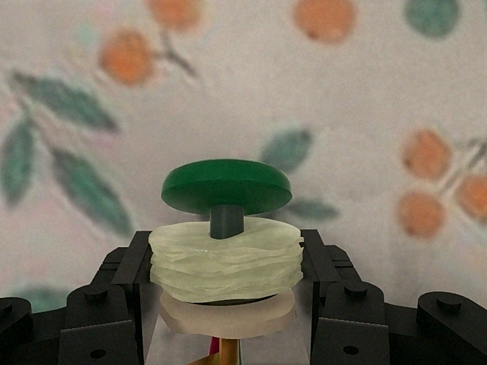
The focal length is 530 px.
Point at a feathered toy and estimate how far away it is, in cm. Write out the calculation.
Location: (217, 281)
Opposite edges: (150, 261), (301, 261)
Size in pixels = 301 − 150 = 151 px
Physical size ≈ 3.8 cm
Depth = focal length × physical size ÷ size in pixels = 530 × 3.8 ÷ 151 = 13.3 cm
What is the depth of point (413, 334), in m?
0.11
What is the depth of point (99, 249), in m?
0.21
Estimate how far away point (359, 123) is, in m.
0.21
